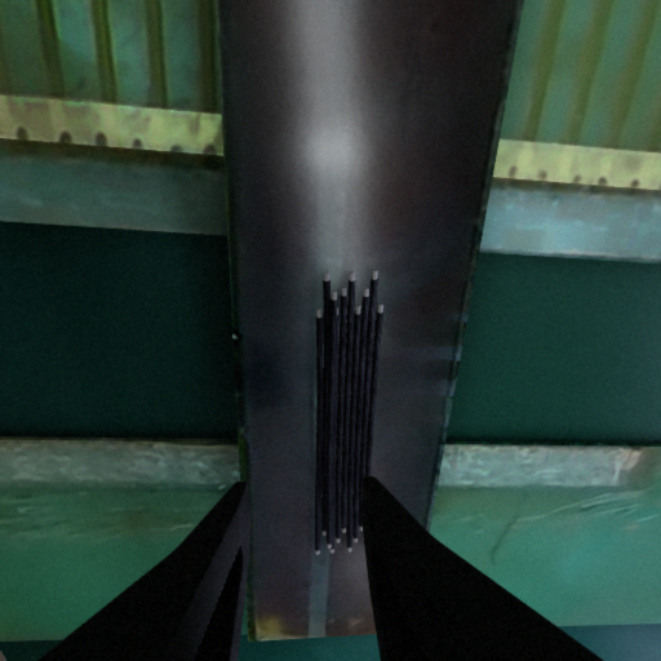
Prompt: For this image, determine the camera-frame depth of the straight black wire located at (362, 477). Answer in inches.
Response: 5.8

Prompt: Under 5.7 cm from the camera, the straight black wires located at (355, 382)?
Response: no

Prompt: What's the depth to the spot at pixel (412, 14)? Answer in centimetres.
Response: 9.8

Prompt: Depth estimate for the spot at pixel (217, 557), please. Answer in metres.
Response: 0.074

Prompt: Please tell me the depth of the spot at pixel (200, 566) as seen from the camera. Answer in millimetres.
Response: 68

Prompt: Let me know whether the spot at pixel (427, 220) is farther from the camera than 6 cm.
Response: yes

